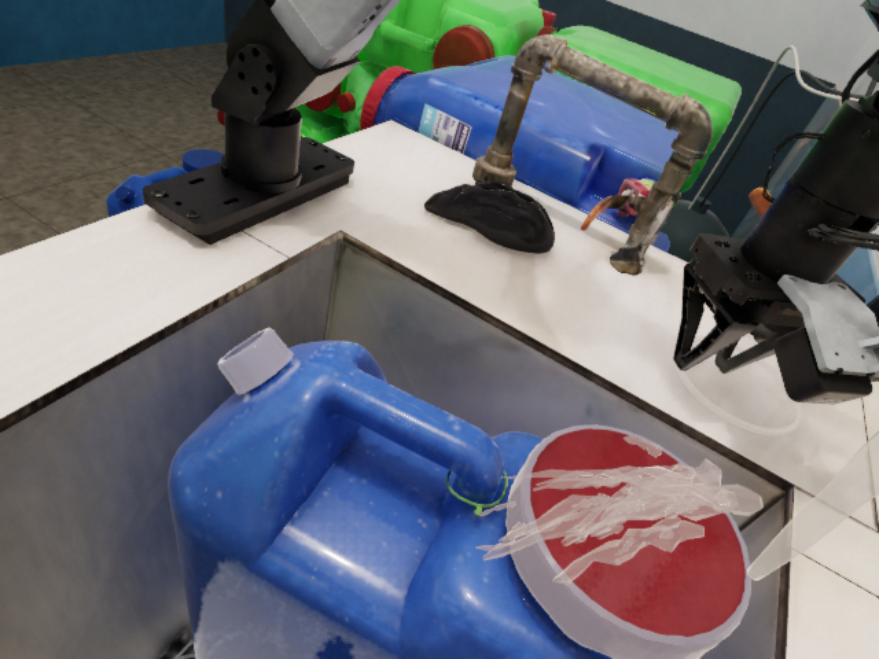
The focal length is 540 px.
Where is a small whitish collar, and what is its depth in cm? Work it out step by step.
Location: (271, 350)
Opposite edges: (228, 379), (282, 341)
Span in pixels = √((282 - 228)² + (379 - 341)²) = 66 px
Real span ≈ 4.0 cm
Depth = focal length · real span / span in pixels = 540 · 4.0 / 66 = 32.7 cm
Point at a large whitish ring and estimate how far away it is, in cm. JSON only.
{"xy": [541, 567], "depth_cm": 26.1}
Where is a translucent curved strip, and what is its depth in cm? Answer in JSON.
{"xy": [795, 426], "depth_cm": 43.6}
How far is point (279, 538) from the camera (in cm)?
31.4
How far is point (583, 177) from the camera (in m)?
0.642
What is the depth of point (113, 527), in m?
0.400
